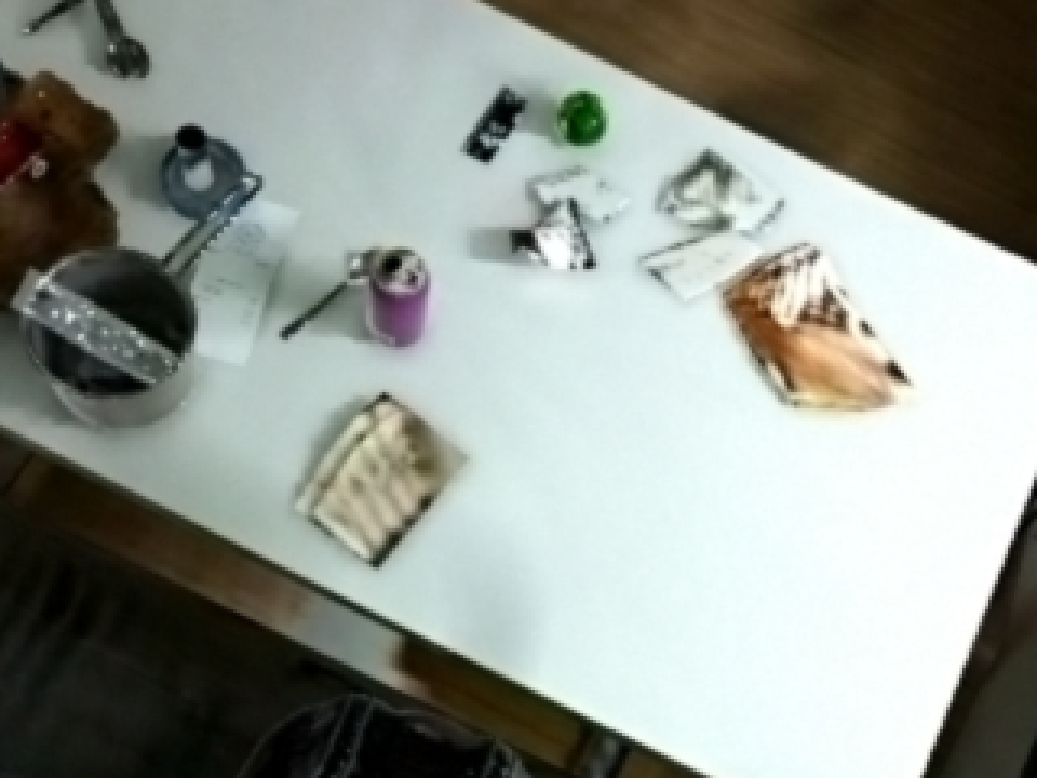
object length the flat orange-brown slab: 0.22m
